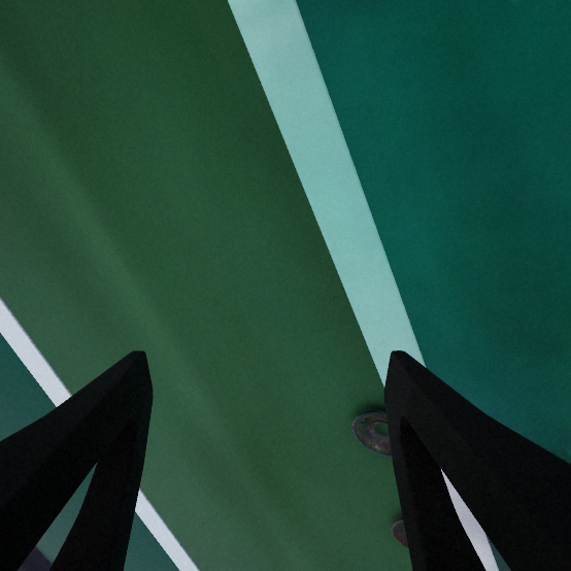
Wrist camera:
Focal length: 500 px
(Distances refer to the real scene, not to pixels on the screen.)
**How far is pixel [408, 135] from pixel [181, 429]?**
About 12.9in

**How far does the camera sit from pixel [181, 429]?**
About 17.5in

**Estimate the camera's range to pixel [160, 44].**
About 10.2in

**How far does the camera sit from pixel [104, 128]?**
About 11.9in

